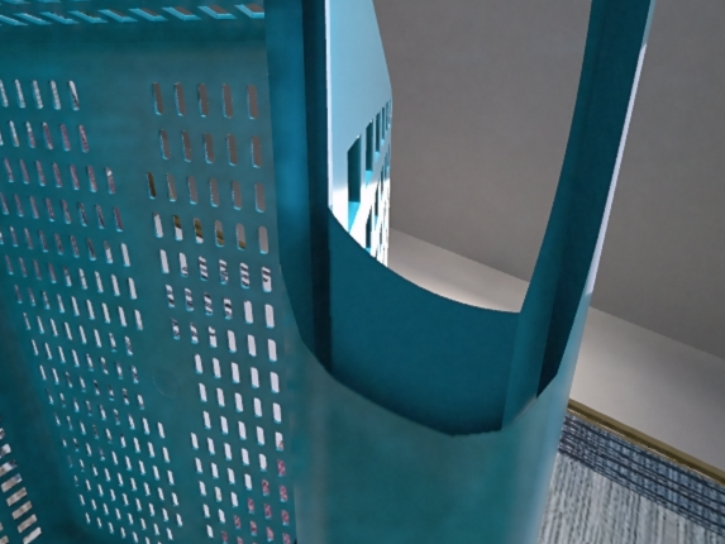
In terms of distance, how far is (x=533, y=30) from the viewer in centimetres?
150.4

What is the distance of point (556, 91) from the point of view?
1609 millimetres

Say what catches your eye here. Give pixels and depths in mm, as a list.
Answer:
- teal plastic basket (424, 442): 17 mm

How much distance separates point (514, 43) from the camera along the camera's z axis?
5.135ft

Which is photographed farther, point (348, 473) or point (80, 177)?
point (80, 177)

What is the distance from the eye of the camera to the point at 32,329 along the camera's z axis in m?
0.21

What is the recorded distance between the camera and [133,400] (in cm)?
20.6

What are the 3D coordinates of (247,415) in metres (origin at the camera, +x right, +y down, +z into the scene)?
(-0.048, 0.057, 0.184)

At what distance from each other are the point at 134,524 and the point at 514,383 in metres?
0.30

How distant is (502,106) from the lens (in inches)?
69.11

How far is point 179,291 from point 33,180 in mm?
75

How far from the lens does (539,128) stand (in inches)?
68.49

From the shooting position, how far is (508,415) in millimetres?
20

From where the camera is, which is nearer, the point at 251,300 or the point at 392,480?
the point at 392,480

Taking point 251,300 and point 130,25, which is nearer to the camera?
point 130,25

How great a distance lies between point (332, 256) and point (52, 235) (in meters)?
0.20

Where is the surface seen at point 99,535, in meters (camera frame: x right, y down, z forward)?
(-0.157, 0.154, 0.273)

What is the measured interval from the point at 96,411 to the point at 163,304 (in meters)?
0.09
